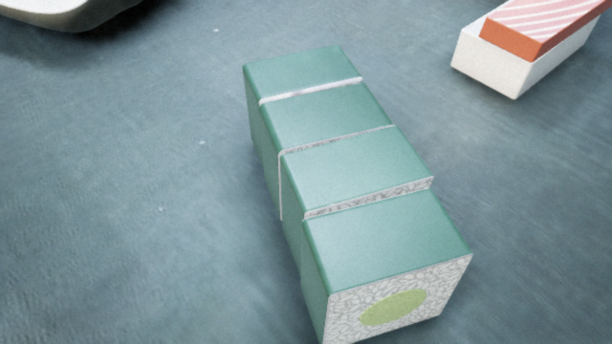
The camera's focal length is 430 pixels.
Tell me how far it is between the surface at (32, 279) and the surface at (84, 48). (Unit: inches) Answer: 5.1
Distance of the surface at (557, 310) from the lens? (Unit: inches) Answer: 5.1
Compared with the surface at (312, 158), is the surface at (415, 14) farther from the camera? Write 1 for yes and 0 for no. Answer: 1
